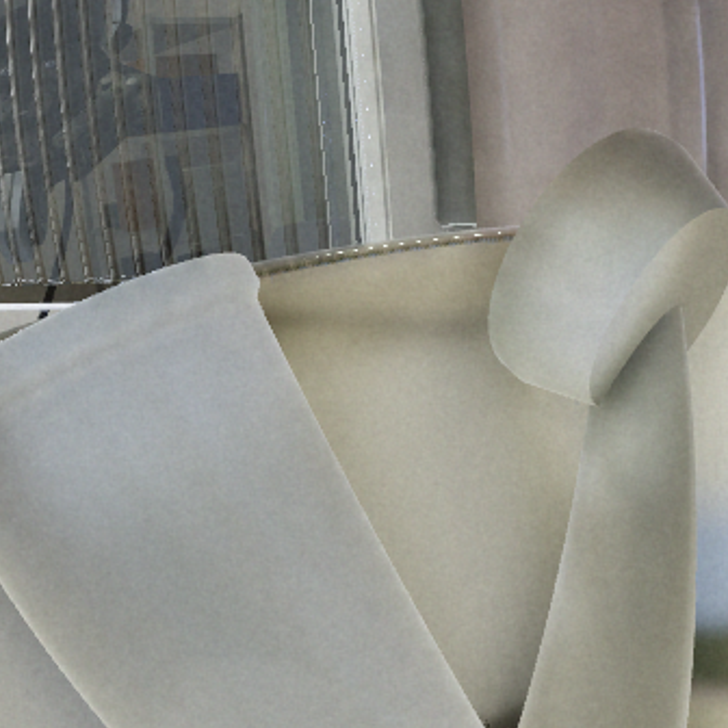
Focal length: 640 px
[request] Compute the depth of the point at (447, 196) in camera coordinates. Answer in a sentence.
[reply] The range from the camera to the point at (447, 196) is 21.7 centimetres.
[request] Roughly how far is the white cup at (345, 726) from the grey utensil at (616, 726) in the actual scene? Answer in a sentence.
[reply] A string stretched from the white cup at (345, 726) to the grey utensil at (616, 726) would measure 4.6 centimetres.
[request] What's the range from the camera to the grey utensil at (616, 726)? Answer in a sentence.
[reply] The grey utensil at (616, 726) is at a depth of 7.0 centimetres.
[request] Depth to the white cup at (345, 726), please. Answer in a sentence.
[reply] The depth of the white cup at (345, 726) is 4.5 centimetres.
